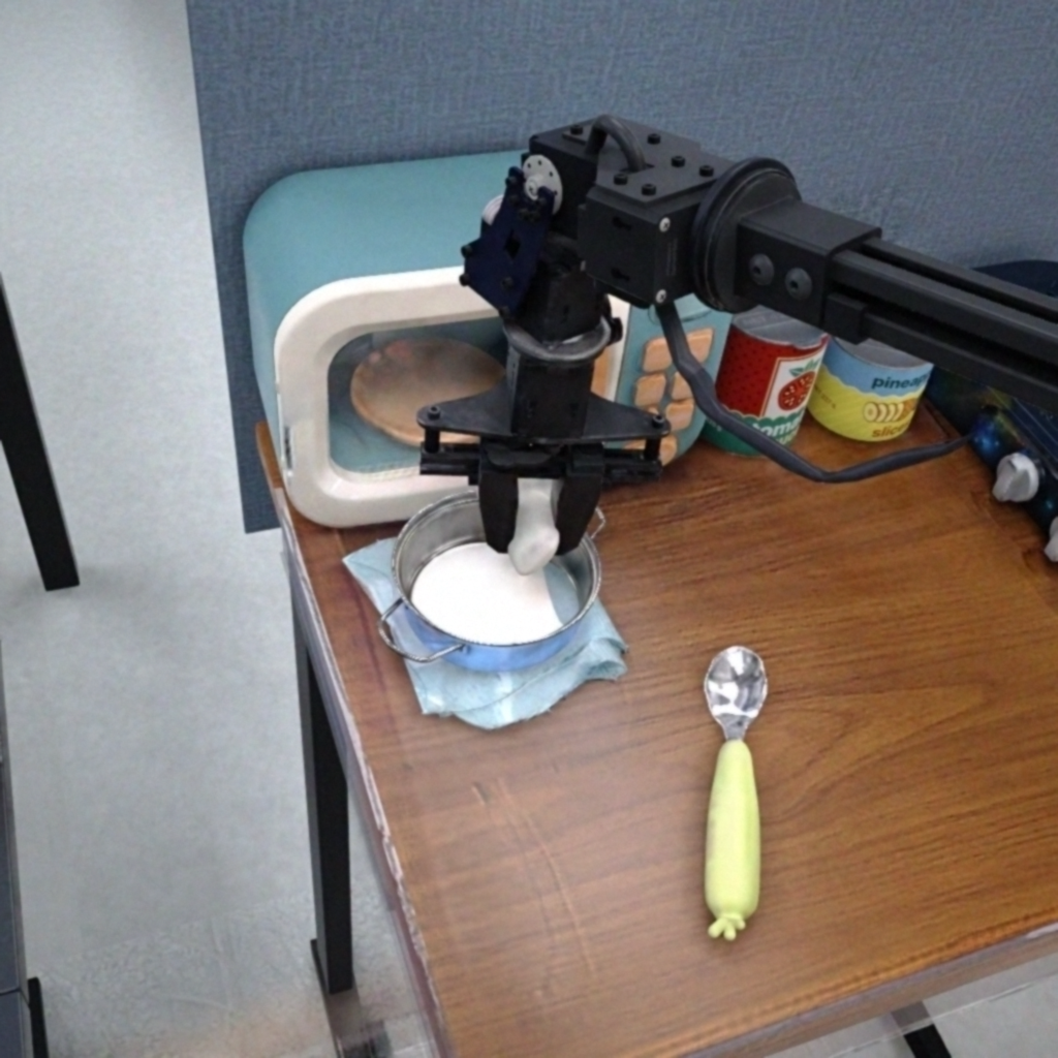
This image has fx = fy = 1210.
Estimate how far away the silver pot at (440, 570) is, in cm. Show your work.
Actual span ≈ 9.8 cm
Edge pixels: (391, 568), (596, 596)
Span in the image = √((596 - 391)² + (596 - 568)²) = 207 px
Depth = focal length · actual span / span in the image = 1210 · 9.8 / 207 = 57.3 cm
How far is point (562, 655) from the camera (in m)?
0.582
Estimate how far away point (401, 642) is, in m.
0.578
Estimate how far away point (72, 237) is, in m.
1.952
